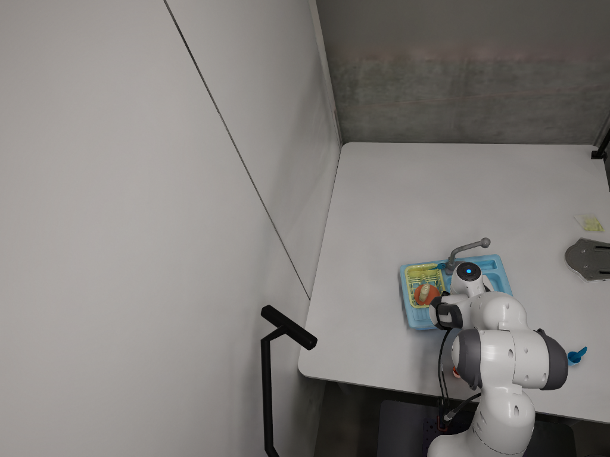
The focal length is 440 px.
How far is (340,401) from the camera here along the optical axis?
2.26 metres

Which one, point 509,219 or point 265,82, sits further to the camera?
point 509,219

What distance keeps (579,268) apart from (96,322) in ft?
5.68

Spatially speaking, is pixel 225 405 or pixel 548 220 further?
pixel 548 220

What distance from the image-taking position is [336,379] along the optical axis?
1687 millimetres

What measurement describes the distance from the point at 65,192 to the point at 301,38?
1173 millimetres

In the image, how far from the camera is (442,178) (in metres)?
2.08

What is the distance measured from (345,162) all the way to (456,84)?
0.65 m

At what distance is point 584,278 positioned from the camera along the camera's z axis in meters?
1.68

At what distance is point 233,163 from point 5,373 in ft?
2.20

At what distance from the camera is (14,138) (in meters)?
0.51

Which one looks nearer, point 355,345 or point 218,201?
point 218,201

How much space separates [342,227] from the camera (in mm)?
2051

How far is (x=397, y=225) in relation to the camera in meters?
2.00

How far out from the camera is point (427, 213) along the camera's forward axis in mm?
1996

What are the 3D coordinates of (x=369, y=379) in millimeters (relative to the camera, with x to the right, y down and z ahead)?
(245, 573, 1662)

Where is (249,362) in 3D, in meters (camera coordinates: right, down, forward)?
(-0.160, 0.384, 1.257)
